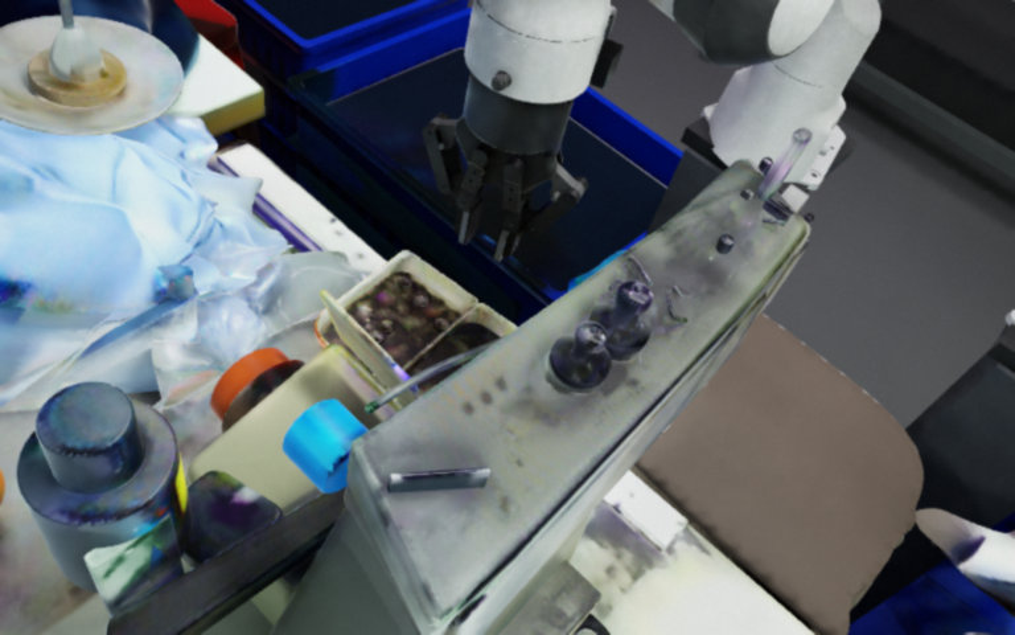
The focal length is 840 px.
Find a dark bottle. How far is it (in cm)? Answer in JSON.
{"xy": [74, 453], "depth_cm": 38.6}
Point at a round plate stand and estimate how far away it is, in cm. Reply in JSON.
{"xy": [57, 68], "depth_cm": 54.0}
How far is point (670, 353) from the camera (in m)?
0.481
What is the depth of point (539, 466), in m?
0.419
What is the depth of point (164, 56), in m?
0.592
